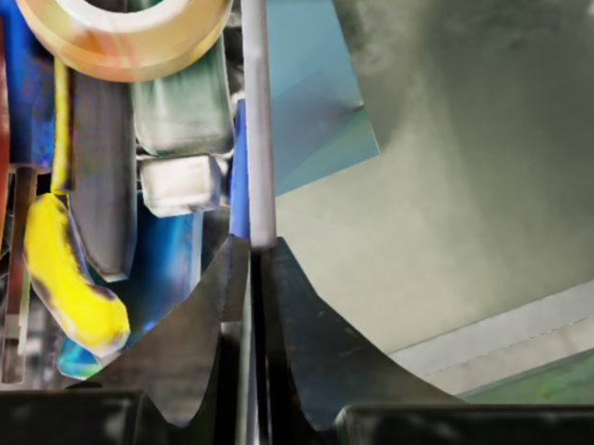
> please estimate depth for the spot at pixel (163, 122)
Approx. 155 millimetres
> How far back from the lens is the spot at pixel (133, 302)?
Approx. 156 millimetres
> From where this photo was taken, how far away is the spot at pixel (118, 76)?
Approx. 149 millimetres
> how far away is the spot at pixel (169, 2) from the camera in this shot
Approx. 146 millimetres
